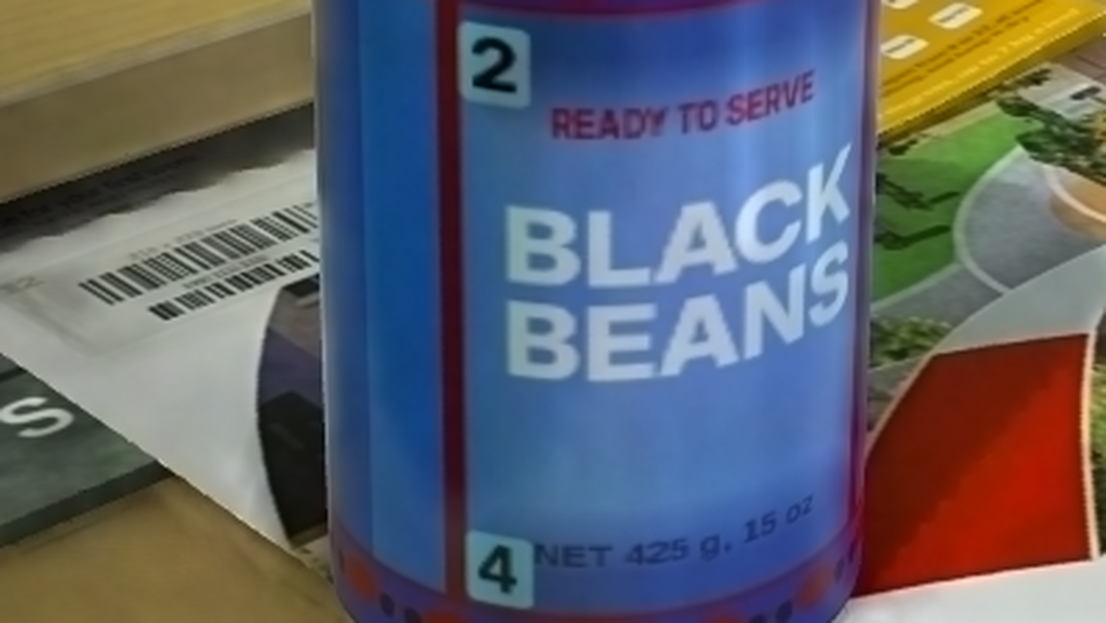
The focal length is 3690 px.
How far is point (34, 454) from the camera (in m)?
0.536
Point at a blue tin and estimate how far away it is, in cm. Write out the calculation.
Position in the image: (576, 109)
Opposite edges: (317, 164), (874, 164)
Apparent span = 874 − 317 = 557 px
Physical span ≈ 7.1 cm
Depth = focal length × physical span ÷ apparent span = 3690 × 7.1 ÷ 557 = 47.0 cm
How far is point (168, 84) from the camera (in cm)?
59.4
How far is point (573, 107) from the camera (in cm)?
44.4
